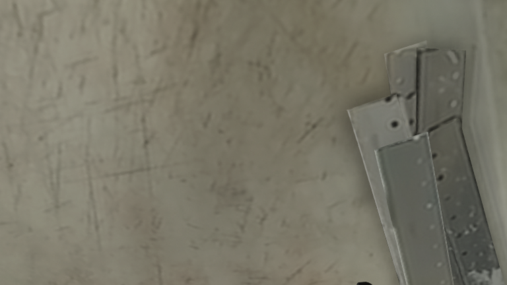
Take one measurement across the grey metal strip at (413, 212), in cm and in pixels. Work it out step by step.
Real size: about 1.5 cm
Endpoints: (390, 216), (440, 208)
Apparent size = sqrt((440 - 390)^2 + (216 - 208)^2) = 51 px
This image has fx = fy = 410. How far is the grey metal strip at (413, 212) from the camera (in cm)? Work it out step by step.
Depth = focal length * real size / apparent size = 410 * 1.5 / 51 = 12.1 cm
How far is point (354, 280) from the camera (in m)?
0.14
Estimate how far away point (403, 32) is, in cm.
10.4
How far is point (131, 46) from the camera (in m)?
0.10
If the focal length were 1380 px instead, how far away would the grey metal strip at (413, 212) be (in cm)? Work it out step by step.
Depth = focal length * real size / apparent size = 1380 * 1.5 / 51 = 40.6 cm
